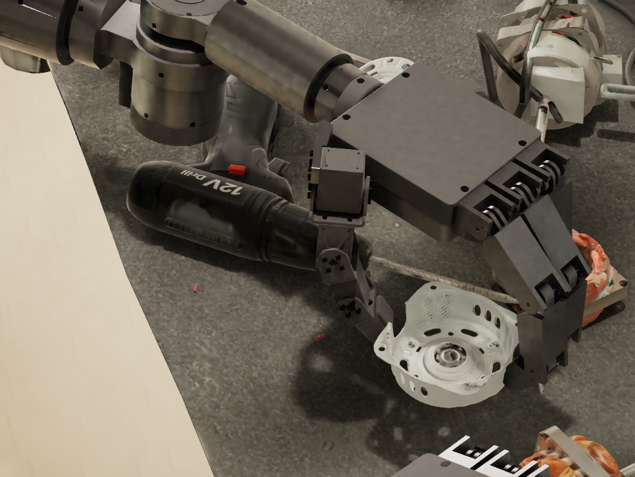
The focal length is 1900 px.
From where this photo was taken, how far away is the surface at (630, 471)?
1.20 meters.
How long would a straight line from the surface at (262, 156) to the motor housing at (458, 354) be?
0.28 meters.
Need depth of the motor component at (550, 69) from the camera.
1.43 meters.
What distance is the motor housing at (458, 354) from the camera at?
1.22 meters.
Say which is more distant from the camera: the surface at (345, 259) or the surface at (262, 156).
The surface at (262, 156).
